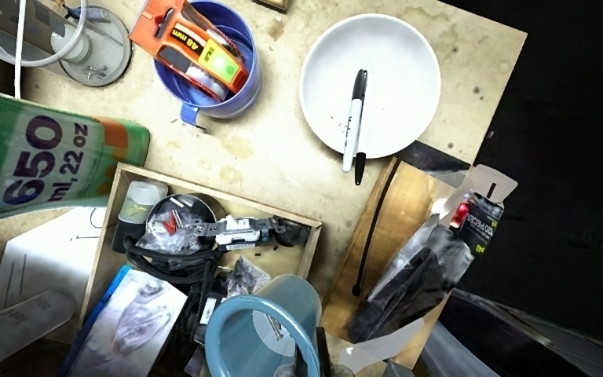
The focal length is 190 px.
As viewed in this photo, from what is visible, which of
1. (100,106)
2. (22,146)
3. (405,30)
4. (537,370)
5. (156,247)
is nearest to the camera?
(22,146)

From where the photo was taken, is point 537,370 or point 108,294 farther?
point 537,370

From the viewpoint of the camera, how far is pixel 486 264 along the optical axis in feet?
4.00

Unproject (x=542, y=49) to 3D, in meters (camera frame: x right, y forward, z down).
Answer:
(1.407, 1.095, -0.815)

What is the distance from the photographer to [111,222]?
0.713ft

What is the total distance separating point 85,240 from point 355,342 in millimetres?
376

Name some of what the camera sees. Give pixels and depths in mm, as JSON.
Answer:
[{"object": "white pen", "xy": [361, 146], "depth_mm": 190}, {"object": "red tape dispenser", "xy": [202, 60], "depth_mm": 179}]

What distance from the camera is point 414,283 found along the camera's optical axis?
20.4 cm

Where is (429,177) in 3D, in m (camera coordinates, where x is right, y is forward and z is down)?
(0.155, 0.226, -0.013)

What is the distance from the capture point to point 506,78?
236 mm

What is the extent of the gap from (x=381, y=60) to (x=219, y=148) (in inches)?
8.93

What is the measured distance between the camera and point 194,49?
175 mm

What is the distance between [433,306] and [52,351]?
540 mm

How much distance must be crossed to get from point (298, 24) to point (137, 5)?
208mm

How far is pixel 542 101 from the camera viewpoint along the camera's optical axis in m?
1.12

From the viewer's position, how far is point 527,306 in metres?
1.24

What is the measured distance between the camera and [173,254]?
0.21 m

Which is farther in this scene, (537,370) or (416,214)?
(537,370)
